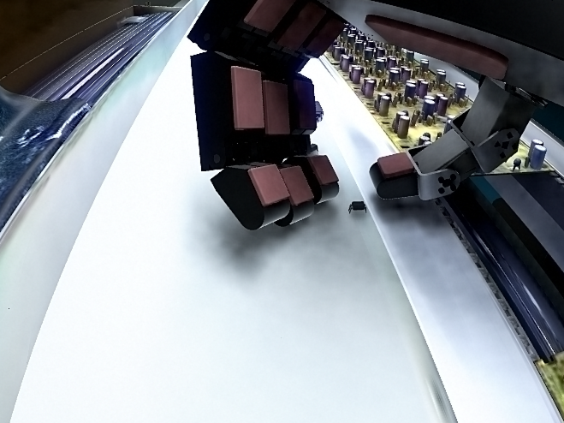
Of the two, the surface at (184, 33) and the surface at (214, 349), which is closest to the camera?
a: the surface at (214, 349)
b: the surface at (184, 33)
a: the surface at (214, 349)
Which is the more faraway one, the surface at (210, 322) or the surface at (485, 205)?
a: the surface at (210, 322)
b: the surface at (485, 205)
b: the surface at (485, 205)
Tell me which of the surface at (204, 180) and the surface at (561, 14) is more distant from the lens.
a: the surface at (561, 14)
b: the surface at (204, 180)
b: the surface at (204, 180)
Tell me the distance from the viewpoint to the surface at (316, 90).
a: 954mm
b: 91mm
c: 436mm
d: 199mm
c: 436mm
